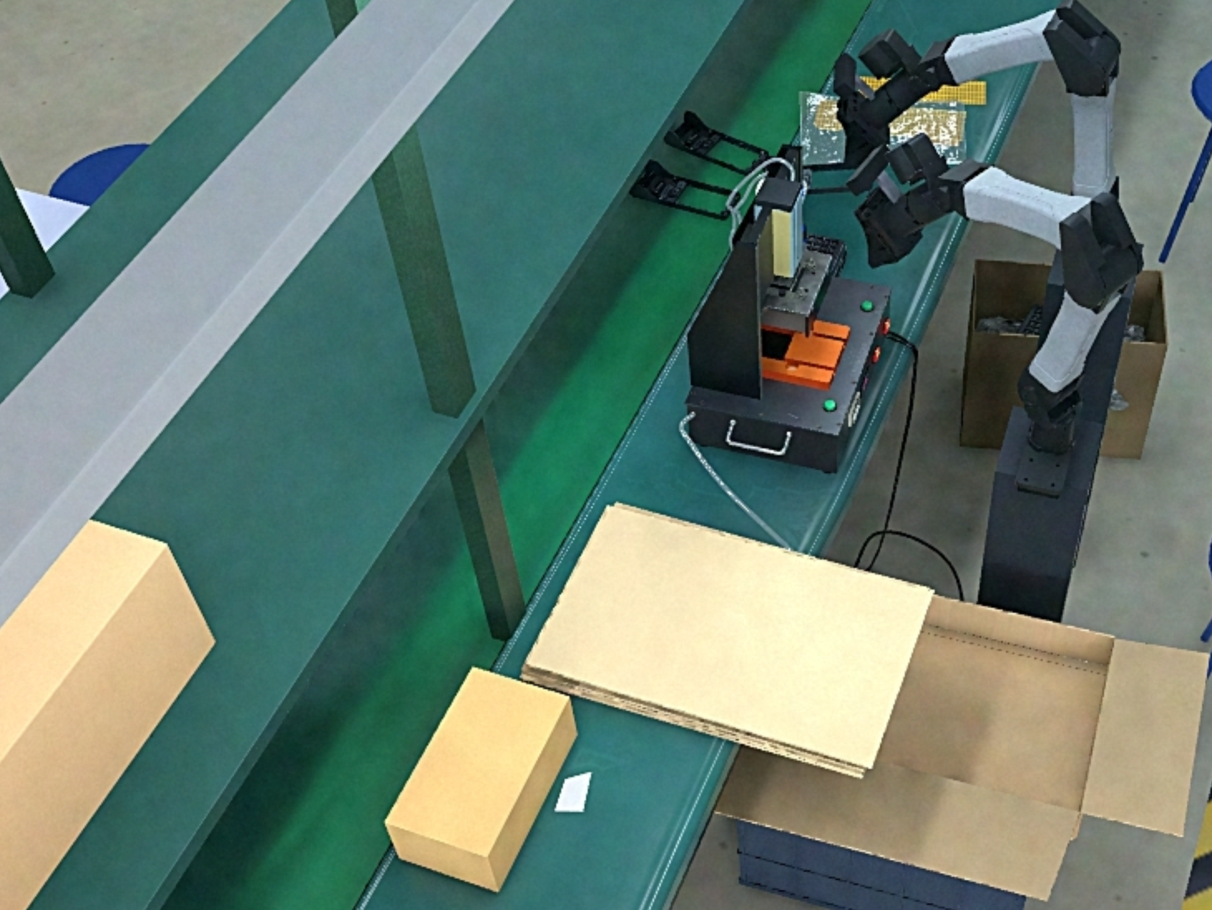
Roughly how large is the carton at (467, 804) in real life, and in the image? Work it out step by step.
Real span ~ 25.6 cm
Edge pixels: (435, 870), (527, 684)
Span in pixels = sqrt((527 - 435)**2 + (870 - 684)**2) = 208 px
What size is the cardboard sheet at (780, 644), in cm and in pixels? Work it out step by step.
Real span ~ 48.3 cm
Edge pixels: (571, 581), (903, 681)
Span in pixels = sqrt((903 - 571)**2 + (681 - 581)**2) = 347 px
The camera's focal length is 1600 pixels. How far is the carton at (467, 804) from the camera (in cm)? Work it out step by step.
Depth = focal length * real span / span in pixels = 1600 * 25.6 / 208 = 196.9 cm
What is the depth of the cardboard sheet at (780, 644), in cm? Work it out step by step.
Depth = focal length * real span / span in pixels = 1600 * 48.3 / 347 = 222.7 cm
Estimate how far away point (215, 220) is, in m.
1.04
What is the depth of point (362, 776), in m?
2.11
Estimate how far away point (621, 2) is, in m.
2.44
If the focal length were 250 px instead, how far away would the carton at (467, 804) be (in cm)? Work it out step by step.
Depth = focal length * real span / span in pixels = 250 * 25.6 / 208 = 30.8 cm
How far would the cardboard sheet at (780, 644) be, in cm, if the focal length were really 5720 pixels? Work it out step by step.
Depth = focal length * real span / span in pixels = 5720 * 48.3 / 347 = 796.2 cm
